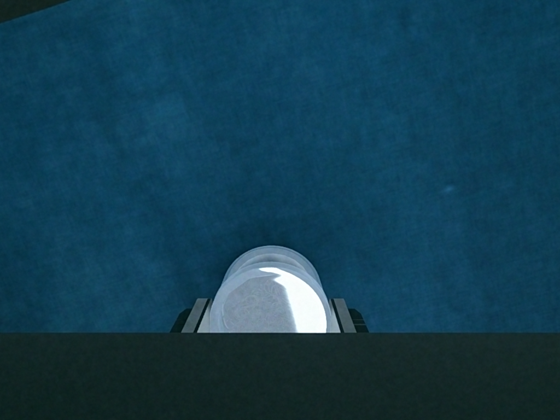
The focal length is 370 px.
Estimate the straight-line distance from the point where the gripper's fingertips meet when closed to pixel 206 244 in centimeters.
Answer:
6.3

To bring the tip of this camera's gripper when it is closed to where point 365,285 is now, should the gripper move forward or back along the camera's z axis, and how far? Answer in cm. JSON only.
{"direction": "forward", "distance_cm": 4.2}

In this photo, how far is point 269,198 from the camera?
0.214 m

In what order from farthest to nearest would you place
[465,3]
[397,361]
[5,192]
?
[5,192] → [465,3] → [397,361]

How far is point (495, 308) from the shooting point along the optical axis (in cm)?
23.0

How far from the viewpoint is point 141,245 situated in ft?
0.721

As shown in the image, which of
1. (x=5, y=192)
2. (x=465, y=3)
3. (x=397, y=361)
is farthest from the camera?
(x=5, y=192)

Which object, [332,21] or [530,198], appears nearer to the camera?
[332,21]

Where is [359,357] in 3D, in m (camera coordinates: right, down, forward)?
(0.005, 0.010, 0.025)

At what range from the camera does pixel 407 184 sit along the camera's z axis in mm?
212

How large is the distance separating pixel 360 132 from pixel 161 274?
0.145m

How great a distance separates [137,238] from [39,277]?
67 millimetres

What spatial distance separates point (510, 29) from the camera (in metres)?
0.194

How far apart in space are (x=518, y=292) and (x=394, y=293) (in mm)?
77

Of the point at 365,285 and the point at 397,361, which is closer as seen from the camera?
the point at 397,361

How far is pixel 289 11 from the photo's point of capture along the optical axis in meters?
0.192

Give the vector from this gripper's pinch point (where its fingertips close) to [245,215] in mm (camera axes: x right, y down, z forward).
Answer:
(-16, -51, 32)

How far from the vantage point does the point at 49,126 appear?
0.204 m

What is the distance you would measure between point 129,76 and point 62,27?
4.1 cm

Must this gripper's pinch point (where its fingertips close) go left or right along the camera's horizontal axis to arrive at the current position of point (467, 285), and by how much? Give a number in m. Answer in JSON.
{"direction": "right", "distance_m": 0.120}

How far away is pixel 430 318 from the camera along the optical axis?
231 mm

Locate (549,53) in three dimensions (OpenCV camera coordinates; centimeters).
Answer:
(14.5, -8.4, 19.7)

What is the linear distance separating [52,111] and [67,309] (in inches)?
4.71

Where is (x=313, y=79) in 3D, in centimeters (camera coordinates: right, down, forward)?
(1.8, -7.1, 19.9)

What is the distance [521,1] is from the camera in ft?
0.628

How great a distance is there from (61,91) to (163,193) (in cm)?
7.7

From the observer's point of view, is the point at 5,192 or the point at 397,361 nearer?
the point at 397,361
